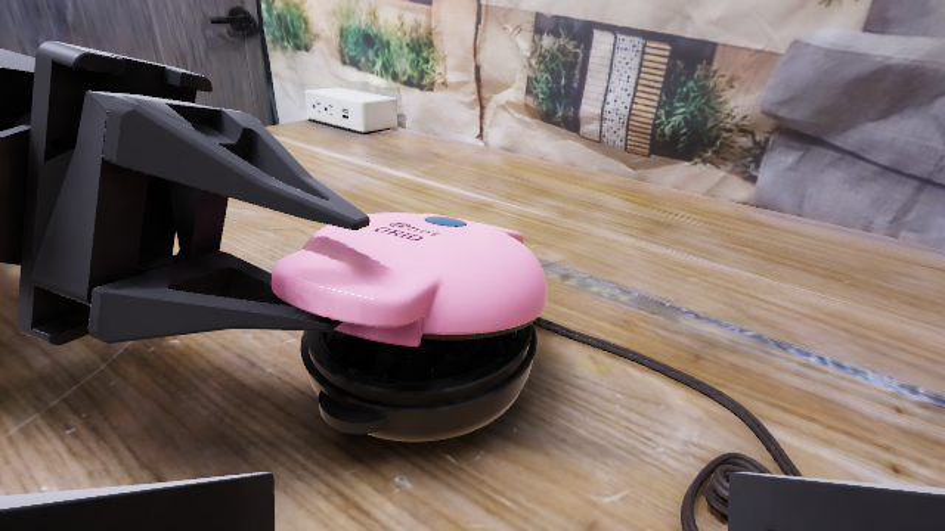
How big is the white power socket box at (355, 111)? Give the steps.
Physical span ≈ 15.3 cm
Opposite edges: (305, 102), (397, 119)
Span in pixels = √((397 - 305)² + (119 - 102)²) = 94 px
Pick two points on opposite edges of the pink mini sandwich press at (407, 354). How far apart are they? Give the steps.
Physical span ≈ 10.7 cm
Opposite edges: (404, 441), (412, 213)
Span in pixels = √((412 - 404)² + (441 - 213)²) = 228 px
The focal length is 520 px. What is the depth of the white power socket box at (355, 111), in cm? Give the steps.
Depth = focal length · physical span / span in pixels = 520 · 15.3 / 94 = 84.6 cm
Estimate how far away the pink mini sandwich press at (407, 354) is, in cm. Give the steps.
Depth = focal length · physical span / span in pixels = 520 · 10.7 / 228 = 24.4 cm
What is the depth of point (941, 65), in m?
0.436
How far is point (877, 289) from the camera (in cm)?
39.4
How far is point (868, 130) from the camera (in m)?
0.481
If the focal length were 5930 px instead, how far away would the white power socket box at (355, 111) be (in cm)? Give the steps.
Depth = focal length · physical span / span in pixels = 5930 · 15.3 / 94 = 965.2 cm
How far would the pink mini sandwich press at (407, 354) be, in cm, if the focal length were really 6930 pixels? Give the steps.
Depth = focal length · physical span / span in pixels = 6930 · 10.7 / 228 = 325.2 cm
